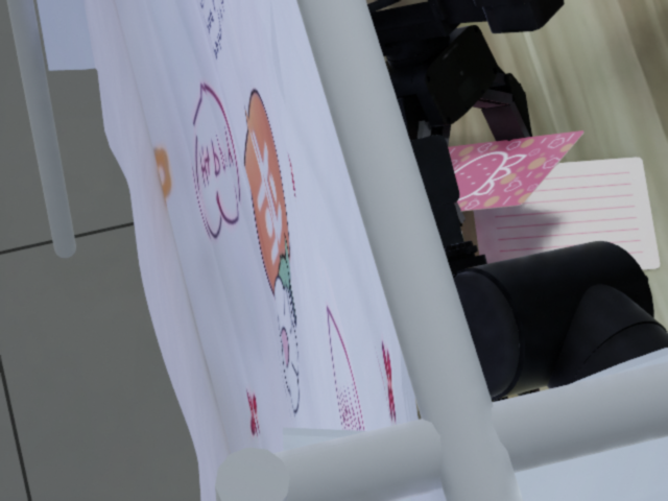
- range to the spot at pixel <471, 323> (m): 1.5
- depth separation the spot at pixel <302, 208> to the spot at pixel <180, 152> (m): 0.7
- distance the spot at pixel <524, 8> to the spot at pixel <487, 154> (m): 0.2
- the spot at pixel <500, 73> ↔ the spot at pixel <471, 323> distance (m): 0.4
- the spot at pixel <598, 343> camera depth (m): 1.5
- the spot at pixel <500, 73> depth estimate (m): 1.9
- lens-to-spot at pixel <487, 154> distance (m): 1.9
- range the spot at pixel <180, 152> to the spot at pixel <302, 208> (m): 0.7
